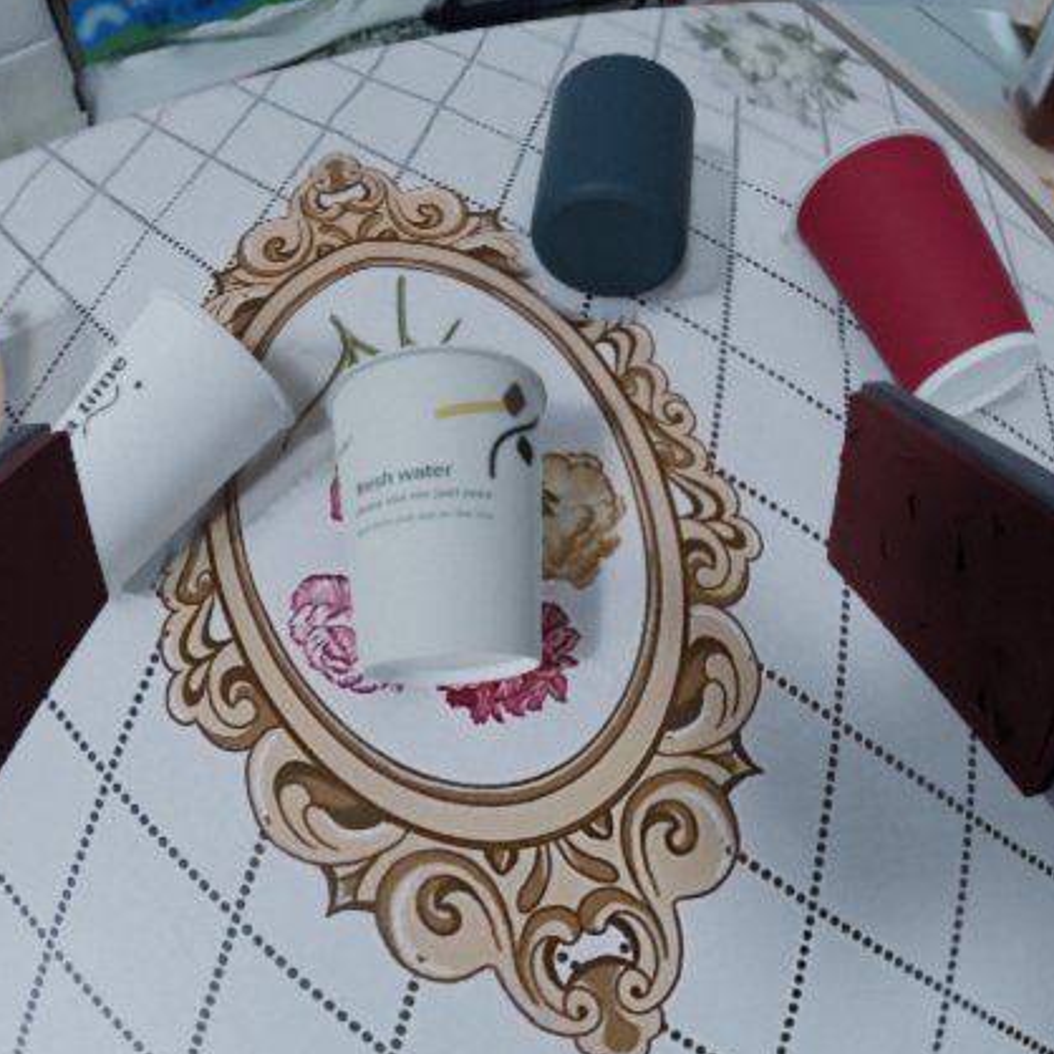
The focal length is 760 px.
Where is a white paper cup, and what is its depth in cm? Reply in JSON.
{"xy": [480, 412], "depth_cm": 21.7}
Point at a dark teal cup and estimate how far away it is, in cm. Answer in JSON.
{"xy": [616, 165], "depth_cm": 27.8}
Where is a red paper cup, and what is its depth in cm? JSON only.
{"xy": [896, 248], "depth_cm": 26.9}
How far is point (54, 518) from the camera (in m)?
0.069
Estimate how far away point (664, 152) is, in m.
0.290
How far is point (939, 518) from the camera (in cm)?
6.2
